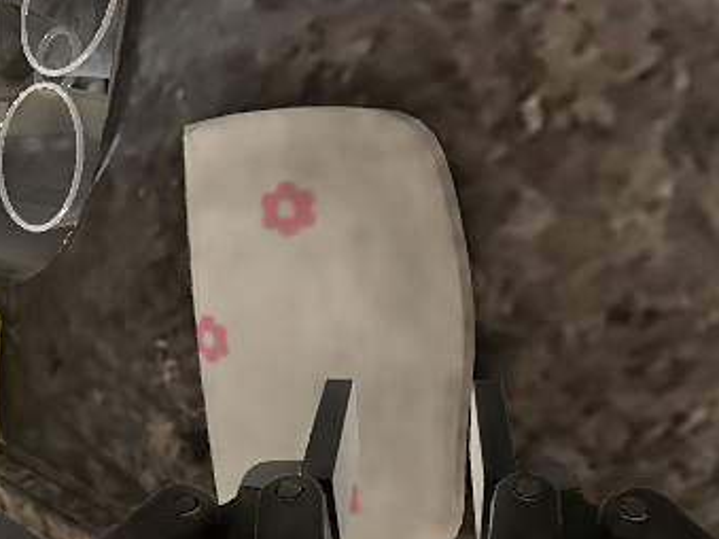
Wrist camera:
The spot at pixel [418, 378] is how far from the camera, in cm?

I'd say 18.2 cm.

I'm trying to tell which is farther from the camera, the spot at pixel [200, 272] or the spot at pixel [365, 149].

Farther: the spot at pixel [200, 272]

Looking at this photo, what's the depth of the spot at pixel [283, 215], in cm?

I'd estimate 19.6 cm.

Distance, the spot at pixel [363, 296] to the spot at pixel [418, 378], in cm?

It's about 2.8 cm.

Looking at this photo, would you say the spot at pixel [136, 512] is nearer to the camera than the spot at pixel [363, 296]?

yes

Is the spot at pixel [329, 128] out past 25 cm from the camera?

no

